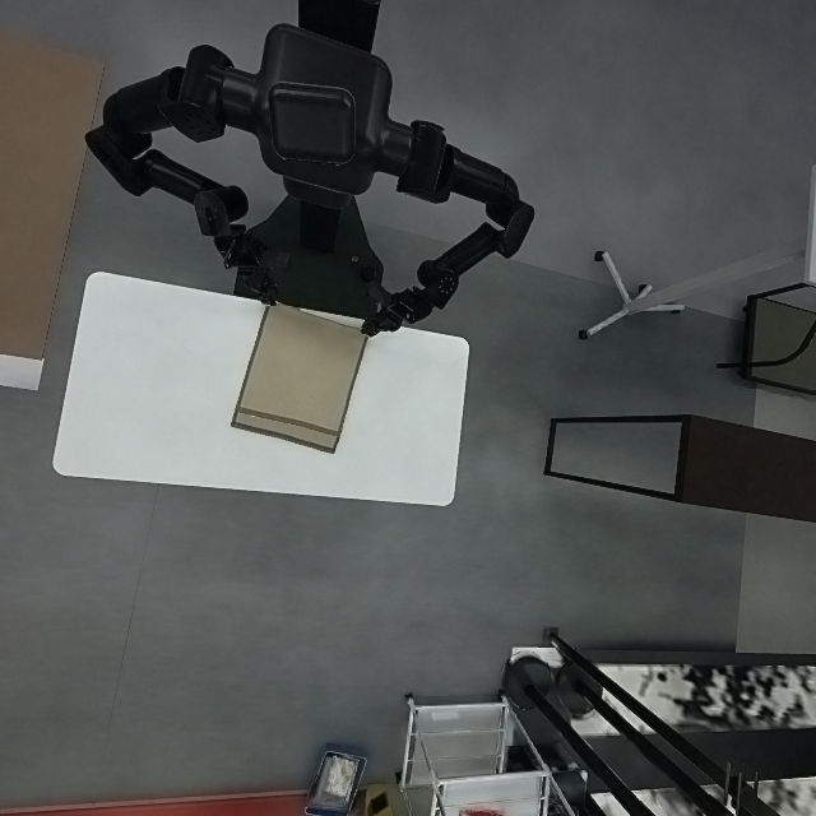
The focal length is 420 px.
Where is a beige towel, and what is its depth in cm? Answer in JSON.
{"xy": [283, 402], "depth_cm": 133.5}
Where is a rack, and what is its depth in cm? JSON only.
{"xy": [434, 774], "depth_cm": 175.9}
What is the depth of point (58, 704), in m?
1.813
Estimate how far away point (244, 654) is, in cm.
200.6
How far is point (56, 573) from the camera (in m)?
1.830
